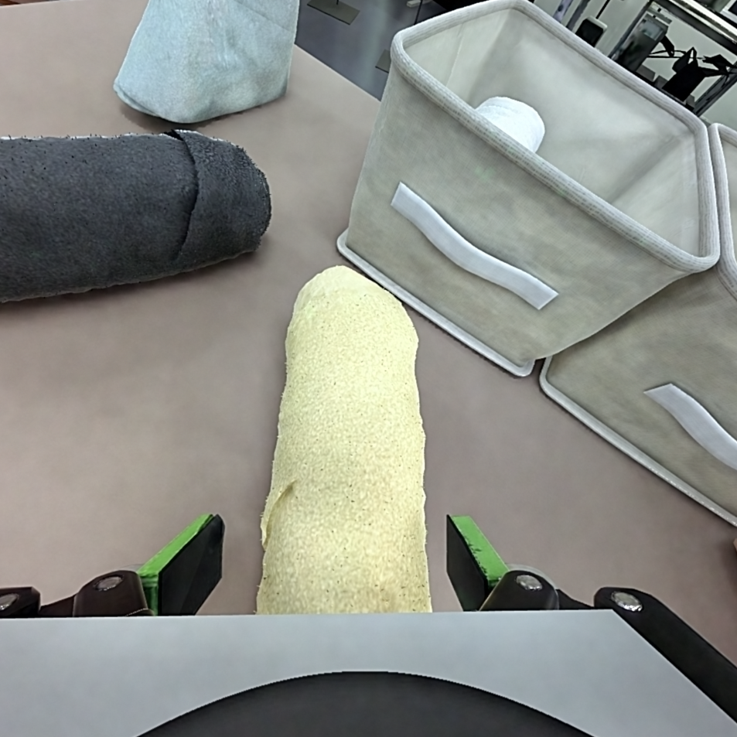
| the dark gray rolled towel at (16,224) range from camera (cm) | 15.7 |
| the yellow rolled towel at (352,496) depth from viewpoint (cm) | 12.7 |
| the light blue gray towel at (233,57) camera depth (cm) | 30.0 |
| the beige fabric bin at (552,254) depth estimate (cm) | 20.0 |
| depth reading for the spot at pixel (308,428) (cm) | 14.3 |
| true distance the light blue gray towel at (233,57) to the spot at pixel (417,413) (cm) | 38.1 |
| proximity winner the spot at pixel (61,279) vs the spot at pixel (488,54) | spot at pixel (61,279) |
